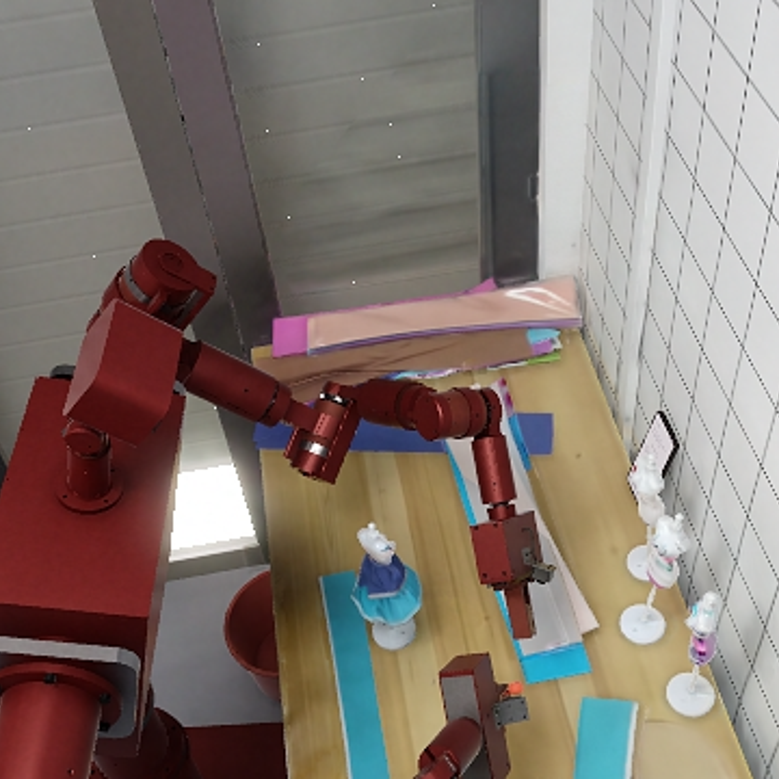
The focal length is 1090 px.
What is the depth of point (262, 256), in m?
1.949
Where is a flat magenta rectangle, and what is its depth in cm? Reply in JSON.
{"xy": [284, 327], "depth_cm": 203.8}
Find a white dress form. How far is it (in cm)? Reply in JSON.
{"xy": [394, 611], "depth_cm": 147.2}
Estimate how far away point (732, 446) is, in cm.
137.3
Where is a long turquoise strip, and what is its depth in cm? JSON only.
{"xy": [353, 639], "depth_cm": 158.9}
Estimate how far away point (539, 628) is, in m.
1.565
